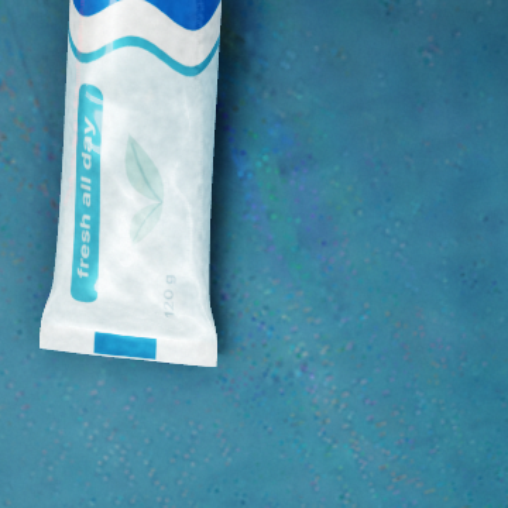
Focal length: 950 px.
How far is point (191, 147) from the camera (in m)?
0.25
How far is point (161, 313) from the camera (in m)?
0.27
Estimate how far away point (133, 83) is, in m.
0.23
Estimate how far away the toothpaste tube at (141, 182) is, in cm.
25.2
